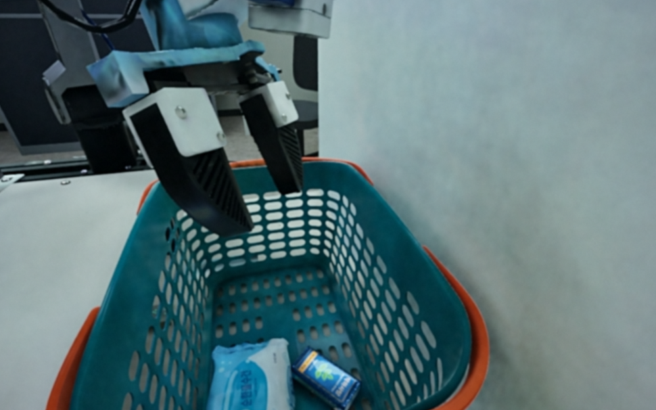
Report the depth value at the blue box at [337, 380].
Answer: Roughly 14.1 inches
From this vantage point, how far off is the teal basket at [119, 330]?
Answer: Roughly 8.9 inches
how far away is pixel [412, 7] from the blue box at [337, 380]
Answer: Roughly 15.6 inches
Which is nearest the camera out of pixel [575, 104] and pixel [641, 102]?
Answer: Pixel [641, 102]
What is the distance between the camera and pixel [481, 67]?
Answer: Roughly 8.6 inches
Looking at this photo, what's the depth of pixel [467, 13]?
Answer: Roughly 8.8 inches
